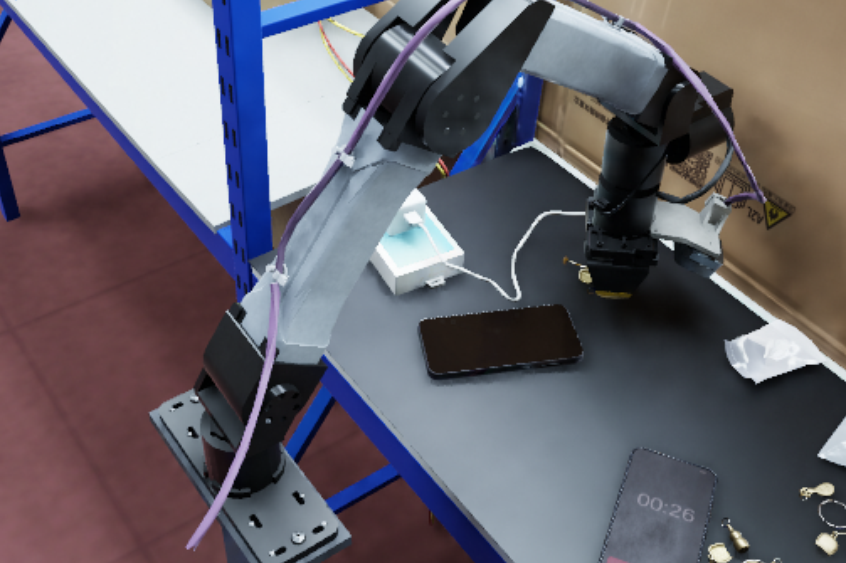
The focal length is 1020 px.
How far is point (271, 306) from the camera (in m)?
0.746
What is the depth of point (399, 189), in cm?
73.0
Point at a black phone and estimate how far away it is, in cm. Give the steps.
Position in the image: (665, 493)
Edges: (614, 512), (706, 539)
Apparent span = √((706 - 614)² + (539 - 512)²) = 96 px
Actual span ≈ 7.7 cm
Distance = focal length · actual span / apparent span = 1020 · 7.7 / 96 = 81.8 cm
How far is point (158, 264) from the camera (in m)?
2.165
